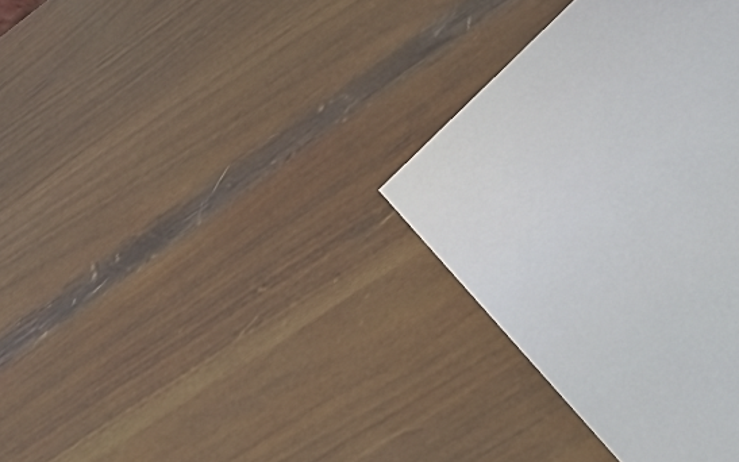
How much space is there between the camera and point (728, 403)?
0.687ft

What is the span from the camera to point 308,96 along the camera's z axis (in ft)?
1.285

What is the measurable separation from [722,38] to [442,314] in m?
0.115

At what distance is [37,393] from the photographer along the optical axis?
390mm

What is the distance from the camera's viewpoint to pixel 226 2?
47.7 centimetres

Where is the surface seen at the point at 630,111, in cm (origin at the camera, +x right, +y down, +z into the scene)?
(7.7, -3.5, 27.9)

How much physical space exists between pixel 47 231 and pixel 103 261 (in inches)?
2.13

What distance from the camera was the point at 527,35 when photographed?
33.1 centimetres

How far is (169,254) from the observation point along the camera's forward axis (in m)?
0.389

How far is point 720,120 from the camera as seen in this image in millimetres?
256

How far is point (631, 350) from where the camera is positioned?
0.766ft

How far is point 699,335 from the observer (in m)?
0.224

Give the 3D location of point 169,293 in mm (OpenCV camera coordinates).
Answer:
(-72, 24, 374)

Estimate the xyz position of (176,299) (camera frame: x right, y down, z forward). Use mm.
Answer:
(-68, 26, 370)

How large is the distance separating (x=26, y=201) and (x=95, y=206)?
2.25 inches
